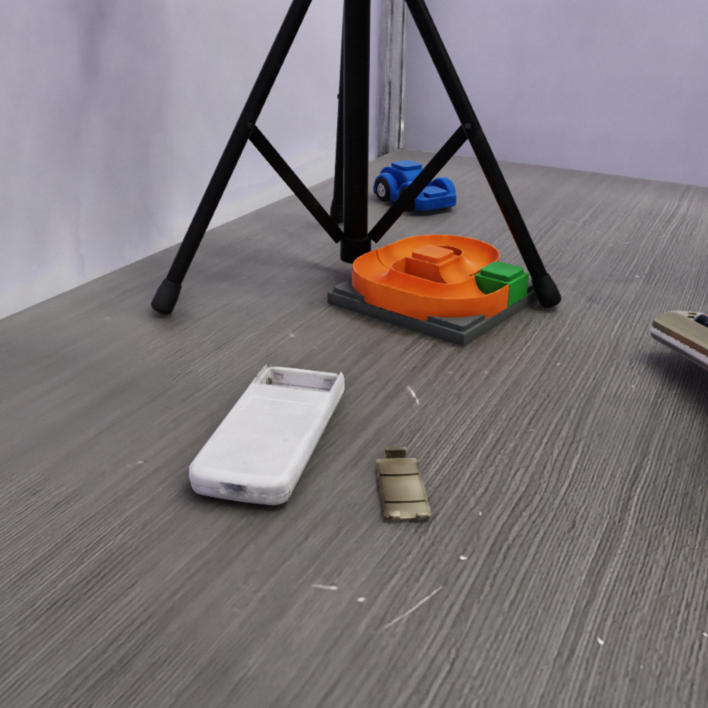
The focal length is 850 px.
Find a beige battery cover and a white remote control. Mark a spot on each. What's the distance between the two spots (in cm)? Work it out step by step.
Beige battery cover: pixel (396, 471), depth ≈ 46.3 cm
White remote control: pixel (274, 413), depth ≈ 48.8 cm
Difference across the image ≈ 7.5 cm
Depth difference = 48.8 − 46.3 = 2.5 cm
Total distance = √(difference across the image² + depth difference²) = √(7.5² + 2.5²) = 7.9 cm
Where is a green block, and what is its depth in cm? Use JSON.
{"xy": [500, 279], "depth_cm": 65.6}
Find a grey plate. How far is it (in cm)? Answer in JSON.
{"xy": [432, 327], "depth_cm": 62.6}
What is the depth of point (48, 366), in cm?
57.6
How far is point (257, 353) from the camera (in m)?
0.600
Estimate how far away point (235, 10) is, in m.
0.897
